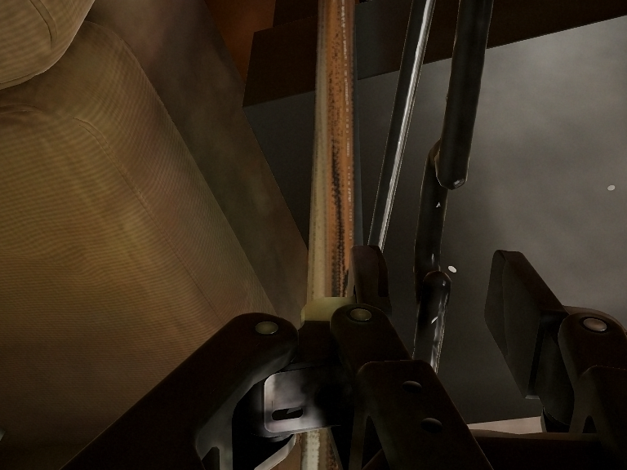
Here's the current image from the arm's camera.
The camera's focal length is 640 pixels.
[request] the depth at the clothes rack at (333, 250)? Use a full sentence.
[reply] From the viewpoint of this photo, the clothes rack at (333, 250) is 10.9 inches away.
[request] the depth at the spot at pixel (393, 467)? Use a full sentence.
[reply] From the viewpoint of this photo, the spot at pixel (393, 467) is 3.4 inches away.
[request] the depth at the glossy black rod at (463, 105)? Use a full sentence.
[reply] From the viewpoint of this photo, the glossy black rod at (463, 105) is 5.4 inches away.
